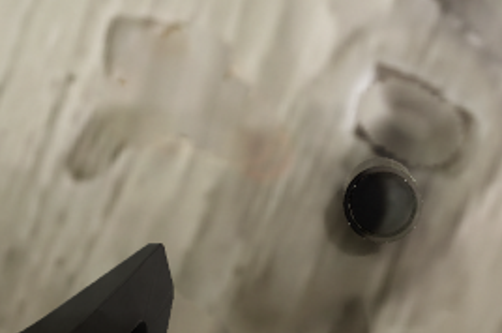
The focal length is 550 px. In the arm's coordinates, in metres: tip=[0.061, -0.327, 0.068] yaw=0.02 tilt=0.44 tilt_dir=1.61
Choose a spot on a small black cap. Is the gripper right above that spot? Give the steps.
Small black cap: at (369, 208)
Going straight down, the gripper lands at: (344, 189)
Gap right in the picture ≈ 0.008 m
Gap up in the picture ≈ -0.003 m
Picture right, in the arm's axes = (cos(yaw), sin(yaw)) = (cos(0.02), sin(0.02)) = (1.000, 0.020)
Picture up, in the arm's axes = (-sin(yaw), cos(yaw)) = (-0.020, 1.000)
Move = gap right * picture right + gap up * picture up = 0.008 * (1.000, 0.020) + (-0.003) * (-0.020, 1.000) = (0.008, -0.003) m
Target = tip + move = (0.061, -0.327) + (0.008, -0.003) = (0.069, -0.330) m
Distance to move = sqrt(0.008^2 + (-0.003)^2) = 0.009 m
Lined up (within 0.02 m)? 0.009 < 0.02, so yes
